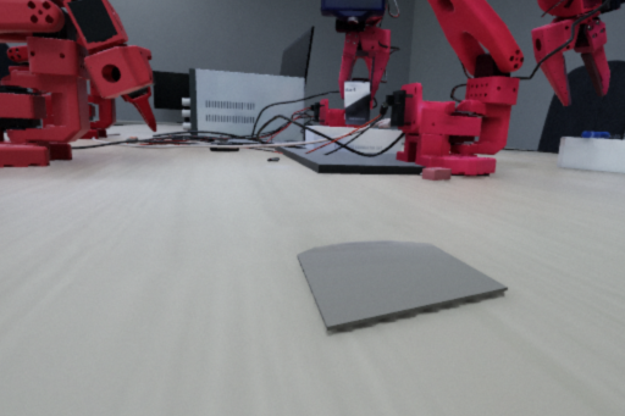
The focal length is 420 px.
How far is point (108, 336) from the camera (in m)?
0.090
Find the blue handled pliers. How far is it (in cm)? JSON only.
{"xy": [599, 134], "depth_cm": 60.7}
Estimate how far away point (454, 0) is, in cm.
42.0
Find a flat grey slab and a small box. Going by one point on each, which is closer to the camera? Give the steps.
Flat grey slab: pixel (370, 281), depth ≈ 12.3 cm
Small box: pixel (360, 115), depth ≈ 61.3 cm
Comparison: 12.3 < 61.3
Closer to the camera: flat grey slab
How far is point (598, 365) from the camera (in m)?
0.088
